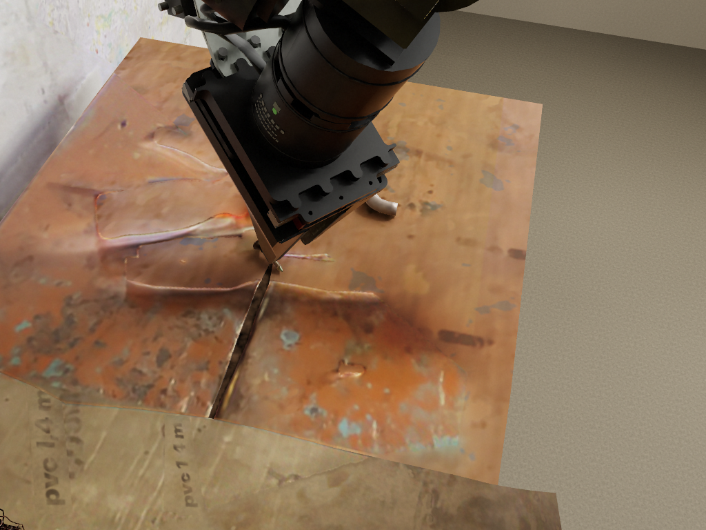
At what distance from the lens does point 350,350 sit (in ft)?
1.57

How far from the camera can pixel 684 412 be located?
4.520 ft

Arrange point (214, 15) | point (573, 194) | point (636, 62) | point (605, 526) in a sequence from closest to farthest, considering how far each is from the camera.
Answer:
point (214, 15) < point (605, 526) < point (573, 194) < point (636, 62)

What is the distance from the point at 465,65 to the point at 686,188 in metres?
0.64

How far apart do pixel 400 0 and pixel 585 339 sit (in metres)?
1.28

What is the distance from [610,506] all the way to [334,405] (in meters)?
0.94

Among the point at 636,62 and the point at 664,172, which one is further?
the point at 636,62

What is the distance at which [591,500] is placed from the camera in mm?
1249

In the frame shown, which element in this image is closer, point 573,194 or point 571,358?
point 571,358

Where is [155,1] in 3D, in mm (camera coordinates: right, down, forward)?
(-194, -259, 802)

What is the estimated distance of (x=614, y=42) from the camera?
88.39 inches

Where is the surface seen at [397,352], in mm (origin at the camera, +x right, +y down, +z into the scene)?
(26, 51, 480)

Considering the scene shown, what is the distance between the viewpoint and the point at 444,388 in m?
0.46

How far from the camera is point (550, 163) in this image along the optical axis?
1841 millimetres

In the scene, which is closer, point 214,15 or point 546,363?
point 214,15

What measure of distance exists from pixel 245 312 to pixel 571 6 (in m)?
2.01

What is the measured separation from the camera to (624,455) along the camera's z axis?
1.31 m

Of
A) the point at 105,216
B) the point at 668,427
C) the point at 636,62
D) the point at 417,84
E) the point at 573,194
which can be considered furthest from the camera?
the point at 636,62

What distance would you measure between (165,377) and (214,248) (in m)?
0.11

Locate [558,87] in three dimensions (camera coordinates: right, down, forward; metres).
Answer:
(0.520, -0.449, 2.066)

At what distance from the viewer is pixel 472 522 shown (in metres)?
0.41

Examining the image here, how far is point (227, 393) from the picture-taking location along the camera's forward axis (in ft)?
1.48

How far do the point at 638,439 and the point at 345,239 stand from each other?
96.5 cm
